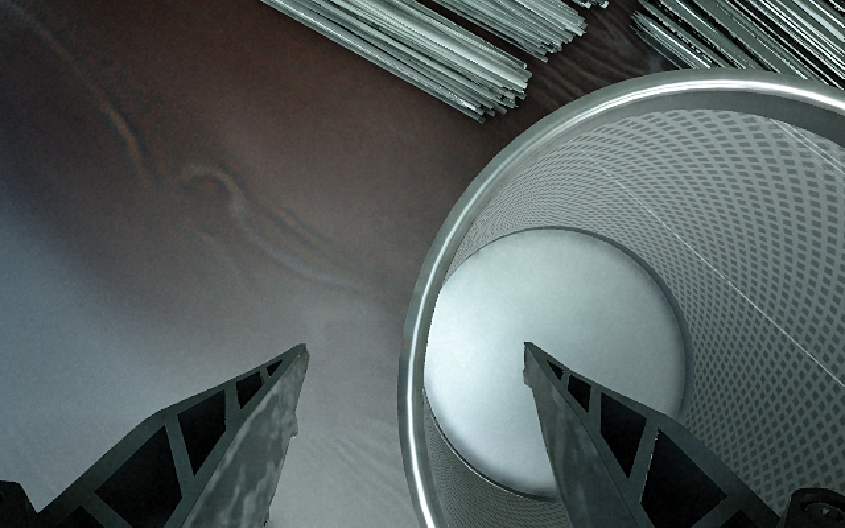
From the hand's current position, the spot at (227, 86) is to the left.
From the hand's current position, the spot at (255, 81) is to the left.
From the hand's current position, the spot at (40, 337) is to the left.
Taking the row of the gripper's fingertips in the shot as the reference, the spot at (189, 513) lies below it.
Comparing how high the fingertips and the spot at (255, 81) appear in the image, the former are lower.
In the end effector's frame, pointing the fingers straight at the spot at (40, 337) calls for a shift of 21.2 cm to the left and 7.0 cm down.
